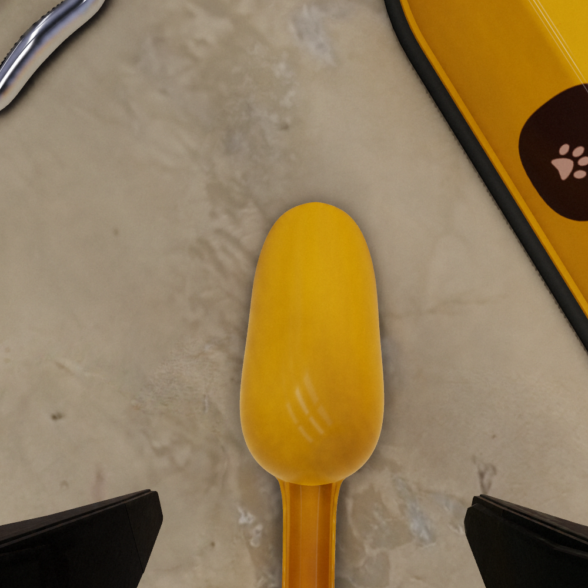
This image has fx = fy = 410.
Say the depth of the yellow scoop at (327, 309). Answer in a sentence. I'd say 6.2 inches.
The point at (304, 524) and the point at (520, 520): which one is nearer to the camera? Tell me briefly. The point at (520, 520), by the look of it.
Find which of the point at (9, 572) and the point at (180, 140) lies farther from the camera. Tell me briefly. The point at (180, 140), by depth.
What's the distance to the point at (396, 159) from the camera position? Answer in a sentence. I'd estimate 7.5 inches.
